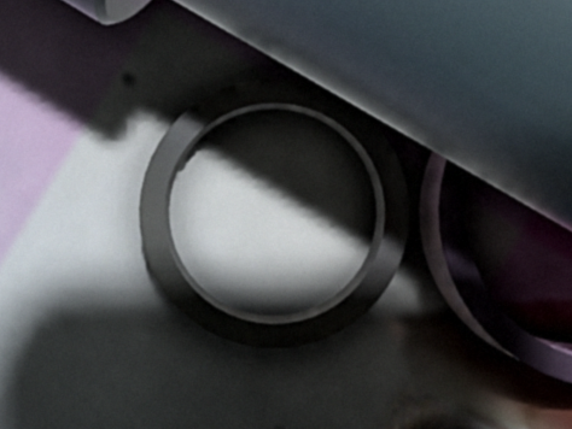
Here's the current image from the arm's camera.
> Estimate how far from the lens the spot at <249, 207> is. [millimetres]
It's 103mm away.
> What distance is the spot at <212, 210> from the camera at? [millimetres]
That's 103mm.
> From this vantage point, how far off is the spot at <443, 354>? [millimetres]
It's 104mm away.
> Estimate how far from the lens the spot at <29, 204> is. [millimetres]
103mm.
